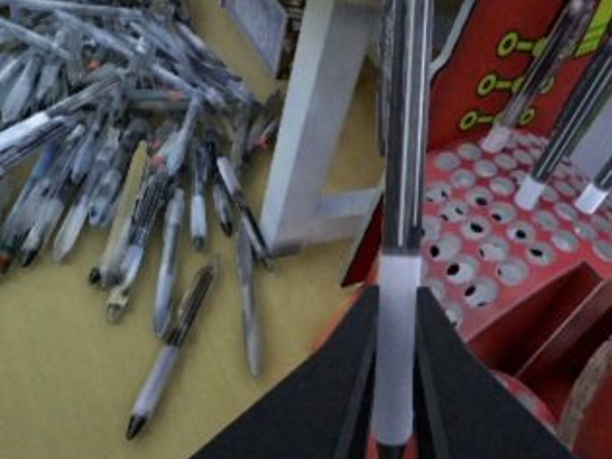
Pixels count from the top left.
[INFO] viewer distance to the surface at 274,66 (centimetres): 60.6
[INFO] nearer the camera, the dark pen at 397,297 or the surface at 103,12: dark pen at 397,297
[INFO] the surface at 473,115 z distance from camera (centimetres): 25.7
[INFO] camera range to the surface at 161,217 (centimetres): 41.1
